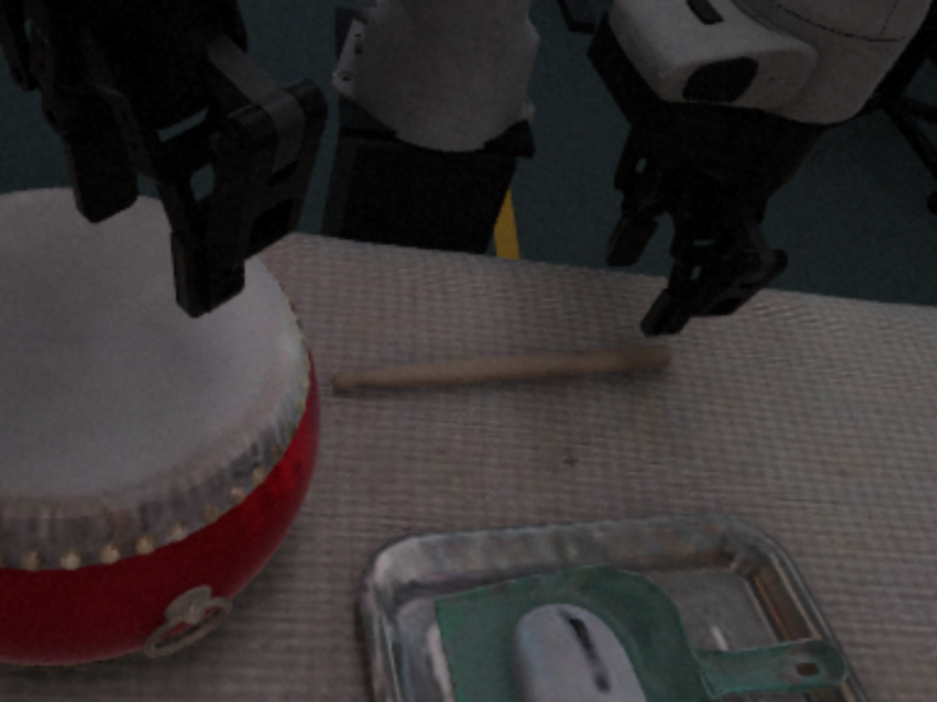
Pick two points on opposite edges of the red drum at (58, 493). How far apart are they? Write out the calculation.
True span ~ 22.9 cm
Endpoints: (58, 188), (58, 670)
Span in the image = 670 - 188 = 482 px
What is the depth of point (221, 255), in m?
0.260
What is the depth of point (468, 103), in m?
0.768
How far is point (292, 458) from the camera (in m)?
0.421
